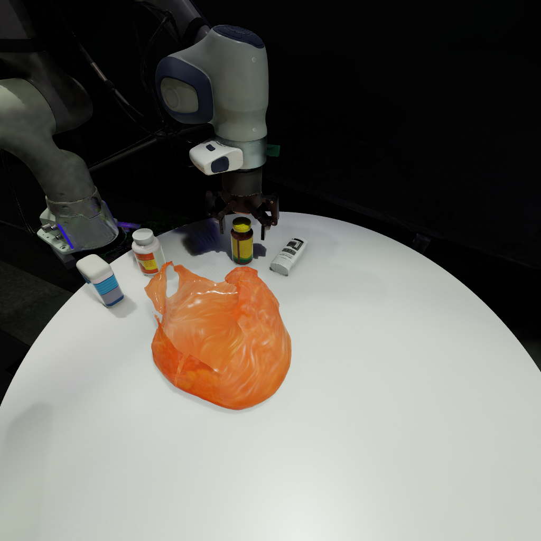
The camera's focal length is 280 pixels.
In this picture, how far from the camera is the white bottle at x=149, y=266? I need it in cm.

59.4

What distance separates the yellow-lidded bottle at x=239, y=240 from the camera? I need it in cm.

59.9

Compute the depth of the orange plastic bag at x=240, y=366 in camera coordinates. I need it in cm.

40.2

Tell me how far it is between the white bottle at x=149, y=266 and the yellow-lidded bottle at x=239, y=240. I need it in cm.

20.0

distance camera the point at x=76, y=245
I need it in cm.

75.5

